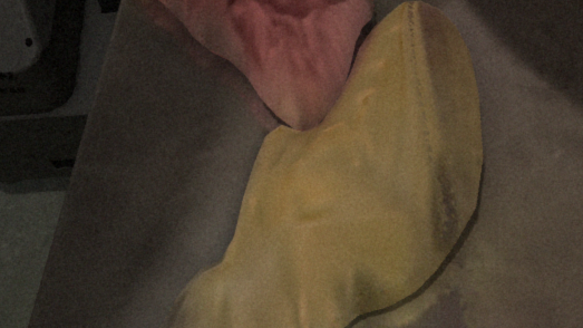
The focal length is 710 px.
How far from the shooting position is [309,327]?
0.880ft

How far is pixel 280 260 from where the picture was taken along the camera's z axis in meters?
0.273

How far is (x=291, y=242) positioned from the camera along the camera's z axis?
0.898ft

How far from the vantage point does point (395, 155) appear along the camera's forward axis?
0.934 ft

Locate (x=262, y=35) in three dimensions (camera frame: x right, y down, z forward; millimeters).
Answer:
(-13, -59, 322)

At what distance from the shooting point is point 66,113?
1.038 metres

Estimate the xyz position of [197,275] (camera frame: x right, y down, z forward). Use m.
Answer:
(-0.037, 0.044, 0.282)

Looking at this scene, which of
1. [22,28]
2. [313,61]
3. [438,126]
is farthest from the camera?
[22,28]

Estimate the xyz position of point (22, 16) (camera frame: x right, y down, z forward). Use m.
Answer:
(-0.355, -0.195, 0.946)

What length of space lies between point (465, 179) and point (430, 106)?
0.111 feet

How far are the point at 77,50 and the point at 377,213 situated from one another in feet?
2.975

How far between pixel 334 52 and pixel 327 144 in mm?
51

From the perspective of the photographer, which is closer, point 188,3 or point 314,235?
point 314,235

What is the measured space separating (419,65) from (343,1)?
5.2cm

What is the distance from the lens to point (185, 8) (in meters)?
0.340

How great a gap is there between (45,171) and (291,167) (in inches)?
38.61

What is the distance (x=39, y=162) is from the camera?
1.154m

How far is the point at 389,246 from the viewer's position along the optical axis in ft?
0.891

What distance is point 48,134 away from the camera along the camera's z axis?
1081 millimetres

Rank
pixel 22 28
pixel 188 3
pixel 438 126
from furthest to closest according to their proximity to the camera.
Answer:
1. pixel 22 28
2. pixel 188 3
3. pixel 438 126

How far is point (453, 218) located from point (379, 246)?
3.3 cm

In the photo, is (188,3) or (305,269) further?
(188,3)
